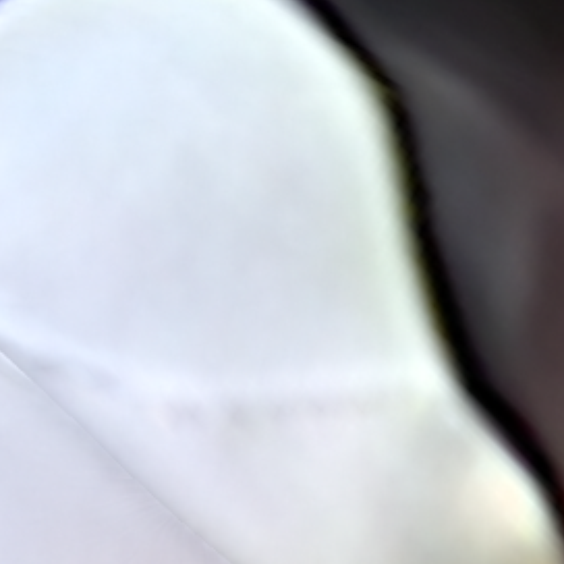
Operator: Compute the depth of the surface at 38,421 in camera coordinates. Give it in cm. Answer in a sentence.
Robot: The surface at 38,421 lies at roughly 38.3 cm from the camera.
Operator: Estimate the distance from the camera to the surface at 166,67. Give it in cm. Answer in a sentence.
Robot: Looking through the camera, the surface at 166,67 is about 40.2 cm away.
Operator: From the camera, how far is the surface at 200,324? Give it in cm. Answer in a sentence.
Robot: From where the picture was taken, the surface at 200,324 is about 38.9 cm away.
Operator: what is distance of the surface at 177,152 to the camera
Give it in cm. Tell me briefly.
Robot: The surface at 177,152 is at a depth of 39.7 cm.
